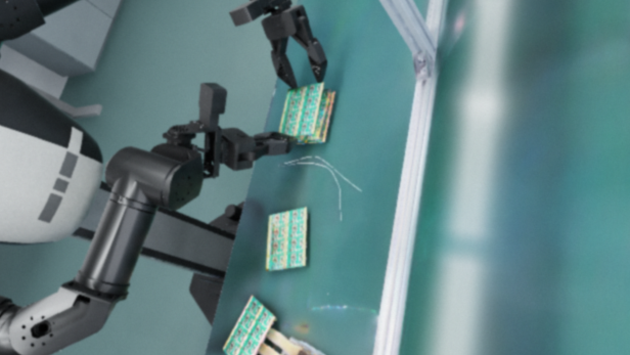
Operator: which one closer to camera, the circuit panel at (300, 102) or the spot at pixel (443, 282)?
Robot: Looks like the spot at pixel (443, 282).
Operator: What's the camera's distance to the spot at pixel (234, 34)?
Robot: Close to 2.69 metres.
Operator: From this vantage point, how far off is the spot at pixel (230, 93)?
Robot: I'd estimate 2.50 metres.
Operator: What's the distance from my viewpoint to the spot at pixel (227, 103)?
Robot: Close to 2.48 metres.
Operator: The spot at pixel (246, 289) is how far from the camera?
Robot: About 0.98 metres from the camera.
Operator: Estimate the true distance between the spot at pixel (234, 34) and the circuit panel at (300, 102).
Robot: Roughly 1.85 metres in a straight line.
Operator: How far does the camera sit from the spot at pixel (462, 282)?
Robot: Somewhere near 0.74 metres.
